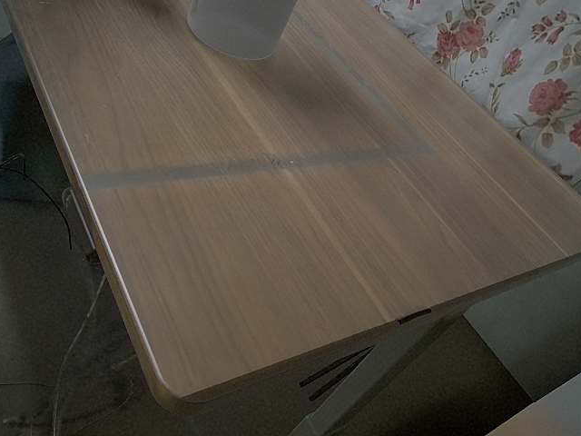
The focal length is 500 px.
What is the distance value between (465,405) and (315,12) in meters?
1.253

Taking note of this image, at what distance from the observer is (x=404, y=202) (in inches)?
23.87

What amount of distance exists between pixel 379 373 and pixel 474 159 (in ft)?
1.154

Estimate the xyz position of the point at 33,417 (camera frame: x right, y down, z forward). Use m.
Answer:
(-0.562, 0.435, 1.084)

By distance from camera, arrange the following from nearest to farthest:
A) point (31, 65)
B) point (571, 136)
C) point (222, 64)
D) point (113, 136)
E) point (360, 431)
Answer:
point (113, 136) < point (31, 65) < point (222, 64) < point (571, 136) < point (360, 431)

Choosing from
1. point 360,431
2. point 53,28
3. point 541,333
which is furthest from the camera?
point 541,333

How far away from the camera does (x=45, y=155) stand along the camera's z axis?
1392mm

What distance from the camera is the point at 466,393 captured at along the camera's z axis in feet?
5.226

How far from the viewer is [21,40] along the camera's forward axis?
1.818 feet

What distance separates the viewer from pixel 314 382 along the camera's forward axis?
141.3 cm

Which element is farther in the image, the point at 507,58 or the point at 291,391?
the point at 291,391

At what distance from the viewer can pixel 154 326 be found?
14.46 inches

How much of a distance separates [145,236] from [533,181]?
622 millimetres

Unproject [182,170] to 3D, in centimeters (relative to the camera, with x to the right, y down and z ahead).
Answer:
(-10.8, -4.8, 49.7)

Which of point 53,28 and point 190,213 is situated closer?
point 190,213

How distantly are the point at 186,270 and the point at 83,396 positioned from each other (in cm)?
92.0

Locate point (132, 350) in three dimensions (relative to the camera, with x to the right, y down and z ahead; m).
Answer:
(-0.407, 0.339, 1.279)

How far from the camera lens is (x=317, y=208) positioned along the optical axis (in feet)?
1.755

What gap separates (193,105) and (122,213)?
201mm

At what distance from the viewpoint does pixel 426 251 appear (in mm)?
554

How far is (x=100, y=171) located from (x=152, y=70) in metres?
0.200

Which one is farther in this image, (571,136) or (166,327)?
(571,136)

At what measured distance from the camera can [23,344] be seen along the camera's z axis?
1187 millimetres
